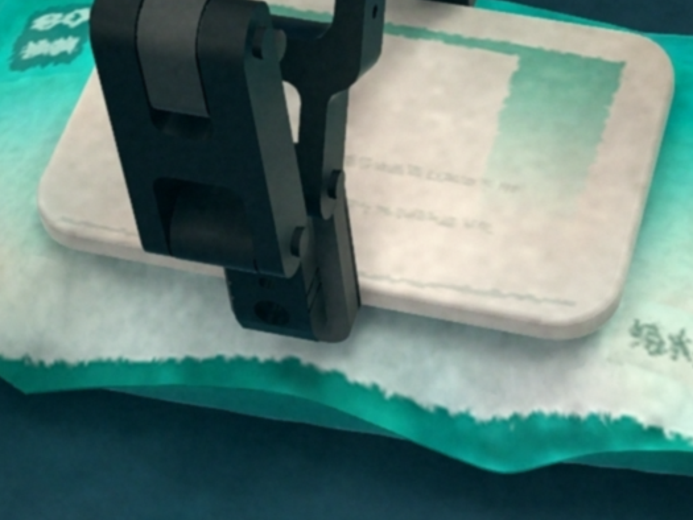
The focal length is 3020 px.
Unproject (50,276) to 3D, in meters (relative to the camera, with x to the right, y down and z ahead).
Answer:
(-0.054, 0.003, 0.554)

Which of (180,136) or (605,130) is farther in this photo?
(605,130)

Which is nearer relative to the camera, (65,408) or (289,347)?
(289,347)

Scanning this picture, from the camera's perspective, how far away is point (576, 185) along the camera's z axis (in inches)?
21.13

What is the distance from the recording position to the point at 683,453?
1.741 ft

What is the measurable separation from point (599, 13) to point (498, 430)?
0.128m

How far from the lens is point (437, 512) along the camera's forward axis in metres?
0.552

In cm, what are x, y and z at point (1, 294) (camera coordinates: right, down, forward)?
(-6.4, 0.6, 55.8)

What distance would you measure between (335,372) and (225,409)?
0.126 feet

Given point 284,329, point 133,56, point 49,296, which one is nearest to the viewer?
point 133,56

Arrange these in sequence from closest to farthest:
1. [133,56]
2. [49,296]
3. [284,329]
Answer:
1. [133,56]
2. [284,329]
3. [49,296]

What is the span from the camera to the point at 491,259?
52.8 centimetres

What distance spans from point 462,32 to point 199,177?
114 mm

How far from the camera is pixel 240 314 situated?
20.47 inches

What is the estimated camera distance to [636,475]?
55.3 cm

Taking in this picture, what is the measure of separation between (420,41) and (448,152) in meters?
0.028

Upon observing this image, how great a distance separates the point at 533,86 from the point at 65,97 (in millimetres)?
92

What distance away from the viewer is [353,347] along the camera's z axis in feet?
1.756

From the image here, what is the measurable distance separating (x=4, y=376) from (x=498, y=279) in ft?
0.324

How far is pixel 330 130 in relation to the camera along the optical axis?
488mm

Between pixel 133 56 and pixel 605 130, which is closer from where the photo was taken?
pixel 133 56

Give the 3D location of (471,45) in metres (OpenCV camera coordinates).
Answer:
(0.023, -0.040, 0.561)

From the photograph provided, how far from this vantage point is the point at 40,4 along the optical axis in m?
0.609
